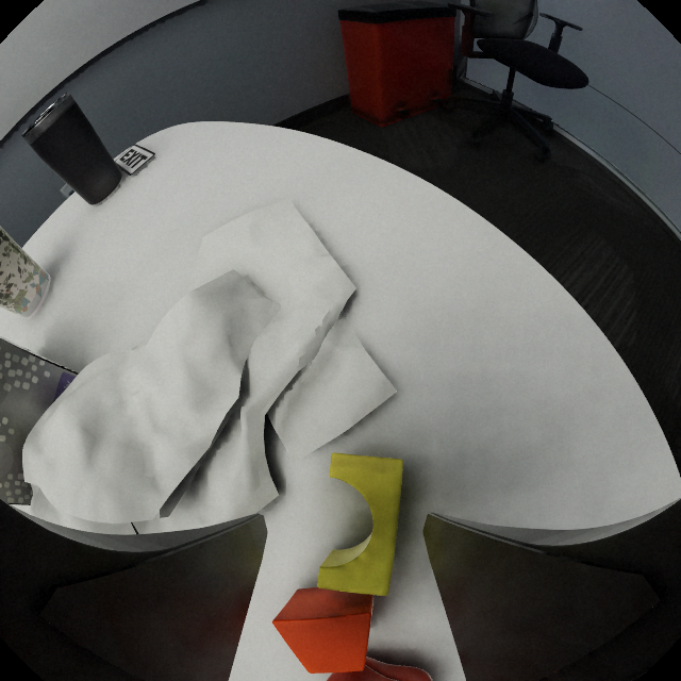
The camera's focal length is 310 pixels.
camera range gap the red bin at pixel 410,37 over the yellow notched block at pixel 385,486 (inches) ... 31.4
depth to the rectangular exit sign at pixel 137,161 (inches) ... 11.6
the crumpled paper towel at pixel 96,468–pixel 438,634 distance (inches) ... 7.5
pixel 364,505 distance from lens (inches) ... 5.5
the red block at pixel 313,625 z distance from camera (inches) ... 3.4
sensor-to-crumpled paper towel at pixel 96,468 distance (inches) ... 4.2
